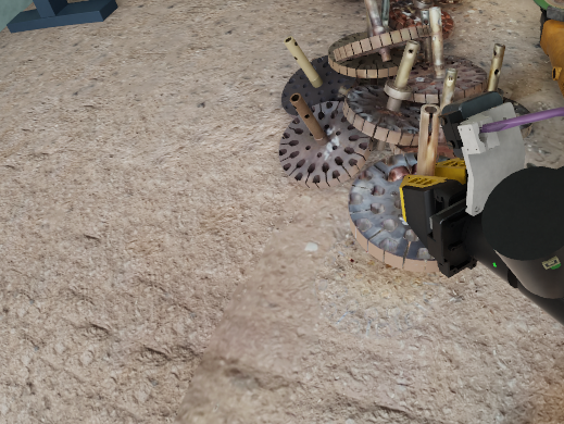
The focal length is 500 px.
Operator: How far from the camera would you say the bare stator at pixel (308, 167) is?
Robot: ~69.1 cm
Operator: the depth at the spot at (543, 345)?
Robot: ~48.0 cm
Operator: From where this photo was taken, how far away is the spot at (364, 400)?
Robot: ~49.6 cm
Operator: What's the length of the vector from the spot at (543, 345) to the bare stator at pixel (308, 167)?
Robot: ~38.5 cm
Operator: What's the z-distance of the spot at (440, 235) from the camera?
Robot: ~33.6 cm
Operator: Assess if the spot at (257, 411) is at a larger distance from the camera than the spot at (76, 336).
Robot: No
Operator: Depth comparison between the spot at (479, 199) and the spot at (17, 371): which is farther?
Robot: The spot at (17, 371)
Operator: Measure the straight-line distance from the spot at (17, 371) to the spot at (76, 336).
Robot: ~11.1 cm
